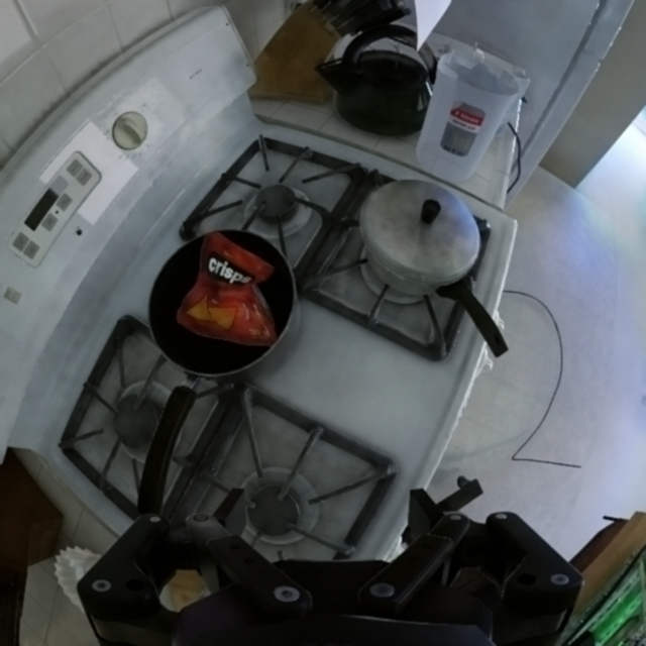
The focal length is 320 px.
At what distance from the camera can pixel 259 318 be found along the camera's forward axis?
1.179ft

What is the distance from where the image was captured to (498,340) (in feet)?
1.13

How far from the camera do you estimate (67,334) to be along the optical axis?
1.281 feet

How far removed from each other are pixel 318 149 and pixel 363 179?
0.11 metres

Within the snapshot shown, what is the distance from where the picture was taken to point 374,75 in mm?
459

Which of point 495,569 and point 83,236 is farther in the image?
point 83,236

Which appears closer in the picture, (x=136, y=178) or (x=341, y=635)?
(x=341, y=635)

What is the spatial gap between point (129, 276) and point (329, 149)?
417 mm

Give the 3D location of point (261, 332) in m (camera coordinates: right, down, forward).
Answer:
(-0.069, 0.011, 0.362)

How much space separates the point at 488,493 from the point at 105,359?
57.91 inches

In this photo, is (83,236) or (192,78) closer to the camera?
(83,236)

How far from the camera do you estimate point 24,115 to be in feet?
0.74

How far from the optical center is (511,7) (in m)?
0.52

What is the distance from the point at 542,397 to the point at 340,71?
1554mm

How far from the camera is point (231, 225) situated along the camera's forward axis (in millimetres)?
525

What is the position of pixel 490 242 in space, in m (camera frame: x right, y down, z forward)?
(0.278, -0.134, 0.479)

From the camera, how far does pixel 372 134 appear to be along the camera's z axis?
0.54m
